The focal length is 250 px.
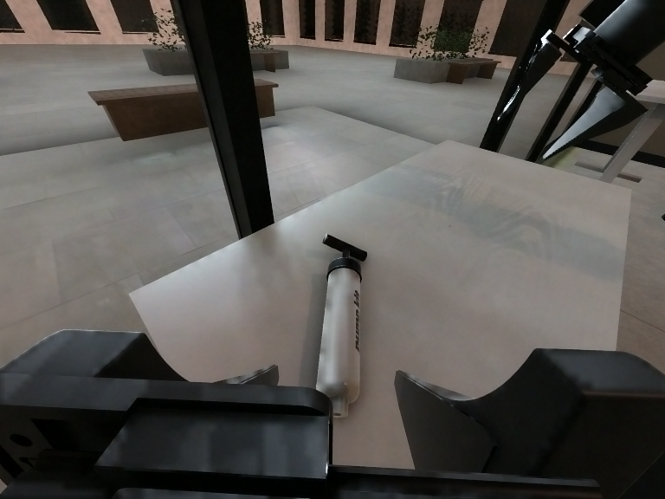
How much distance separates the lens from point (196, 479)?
3.1cm

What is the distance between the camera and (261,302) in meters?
0.272

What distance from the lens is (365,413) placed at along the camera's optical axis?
197mm

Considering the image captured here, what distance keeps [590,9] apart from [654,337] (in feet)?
4.960

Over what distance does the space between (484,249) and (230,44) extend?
426 millimetres

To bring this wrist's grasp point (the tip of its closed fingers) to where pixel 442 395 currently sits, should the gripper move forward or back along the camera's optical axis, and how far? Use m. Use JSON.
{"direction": "back", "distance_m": 0.060}

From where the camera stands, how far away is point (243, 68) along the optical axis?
329 mm

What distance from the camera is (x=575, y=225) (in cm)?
40.8

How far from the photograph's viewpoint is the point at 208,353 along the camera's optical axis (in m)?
0.228

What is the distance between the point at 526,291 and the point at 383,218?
0.208 metres

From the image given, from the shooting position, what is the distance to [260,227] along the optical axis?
48.5 centimetres

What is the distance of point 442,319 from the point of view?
10.43 inches

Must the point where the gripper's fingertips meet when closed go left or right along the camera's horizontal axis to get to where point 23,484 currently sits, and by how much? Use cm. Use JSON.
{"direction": "left", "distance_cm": 4.4}

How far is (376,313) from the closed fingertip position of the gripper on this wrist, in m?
0.125

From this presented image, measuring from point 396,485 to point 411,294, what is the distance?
267 mm

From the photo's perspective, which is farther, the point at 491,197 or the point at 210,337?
the point at 491,197

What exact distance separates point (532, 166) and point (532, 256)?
1.222 ft

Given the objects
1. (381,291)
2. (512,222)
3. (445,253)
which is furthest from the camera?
(512,222)

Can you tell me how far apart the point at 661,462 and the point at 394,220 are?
598mm

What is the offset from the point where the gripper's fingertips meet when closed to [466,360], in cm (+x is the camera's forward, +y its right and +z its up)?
(8.1, 12.2, -2.8)

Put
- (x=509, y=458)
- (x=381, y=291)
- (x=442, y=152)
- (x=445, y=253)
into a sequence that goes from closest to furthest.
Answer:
1. (x=509, y=458)
2. (x=381, y=291)
3. (x=445, y=253)
4. (x=442, y=152)

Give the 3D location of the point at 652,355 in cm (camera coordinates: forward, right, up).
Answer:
(103.1, 132.2, -43.8)

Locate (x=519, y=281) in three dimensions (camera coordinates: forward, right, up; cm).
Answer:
(31.0, 23.3, -3.9)

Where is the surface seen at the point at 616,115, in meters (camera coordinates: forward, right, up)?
(0.267, 0.303, 0.143)

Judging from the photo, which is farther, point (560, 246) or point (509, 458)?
point (560, 246)

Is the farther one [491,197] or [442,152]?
[442,152]

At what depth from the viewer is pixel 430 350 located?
0.238m
